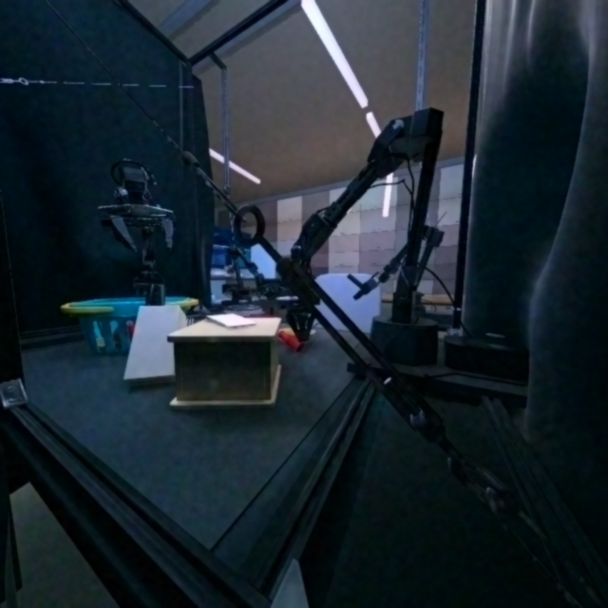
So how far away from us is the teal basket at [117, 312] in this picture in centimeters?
Estimated at 51.3 centimeters.

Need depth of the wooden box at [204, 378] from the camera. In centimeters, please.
It's 32.0 centimeters away.

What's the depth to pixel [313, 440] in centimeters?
Estimated at 26.2 centimeters.

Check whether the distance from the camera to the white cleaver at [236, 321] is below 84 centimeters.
yep

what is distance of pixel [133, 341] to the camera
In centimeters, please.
Roughly 39.7 centimeters.

